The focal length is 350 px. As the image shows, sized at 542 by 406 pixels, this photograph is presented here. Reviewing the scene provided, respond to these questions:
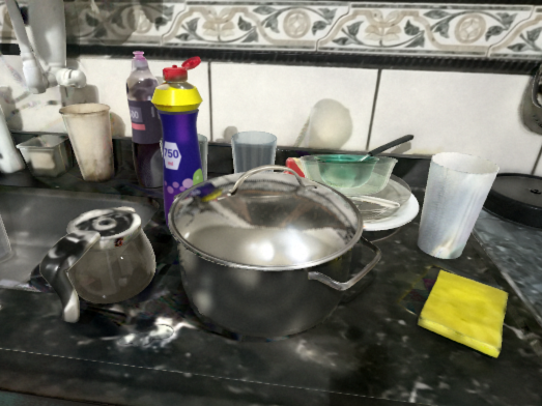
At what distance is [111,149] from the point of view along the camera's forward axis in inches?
30.37

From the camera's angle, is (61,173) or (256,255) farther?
(61,173)

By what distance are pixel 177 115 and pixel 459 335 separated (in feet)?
1.491

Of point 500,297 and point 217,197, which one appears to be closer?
point 217,197

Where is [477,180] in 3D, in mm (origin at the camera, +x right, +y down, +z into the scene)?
(277, -30, 490)

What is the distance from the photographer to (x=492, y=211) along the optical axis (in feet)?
2.225

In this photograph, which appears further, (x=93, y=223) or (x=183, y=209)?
(x=93, y=223)

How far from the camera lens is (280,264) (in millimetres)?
339

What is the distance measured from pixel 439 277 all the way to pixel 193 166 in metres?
0.392

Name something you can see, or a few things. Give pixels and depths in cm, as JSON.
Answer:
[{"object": "cooking pot", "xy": [319, 295], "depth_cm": 38.2}, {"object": "glass coffee jug", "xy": [103, 268], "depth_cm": 41.4}, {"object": "purple detergent bottle", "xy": [175, 113], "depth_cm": 51.9}, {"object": "beige plastic cup", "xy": [91, 143], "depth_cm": 72.5}, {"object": "white plastic cup", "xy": [451, 216], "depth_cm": 52.4}, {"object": "yellow sponge", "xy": [456, 301], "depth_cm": 44.6}]

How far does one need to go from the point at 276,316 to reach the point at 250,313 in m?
0.028

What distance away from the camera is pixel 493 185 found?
0.714 m

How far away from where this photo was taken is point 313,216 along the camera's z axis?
383 millimetres

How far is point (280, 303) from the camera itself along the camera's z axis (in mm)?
365

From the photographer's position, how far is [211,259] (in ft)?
1.119

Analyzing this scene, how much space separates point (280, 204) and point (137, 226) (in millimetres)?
189

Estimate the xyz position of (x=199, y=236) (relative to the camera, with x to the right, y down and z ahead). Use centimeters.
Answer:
(-7.5, 3.5, 36.4)

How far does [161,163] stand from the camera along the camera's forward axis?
733 mm
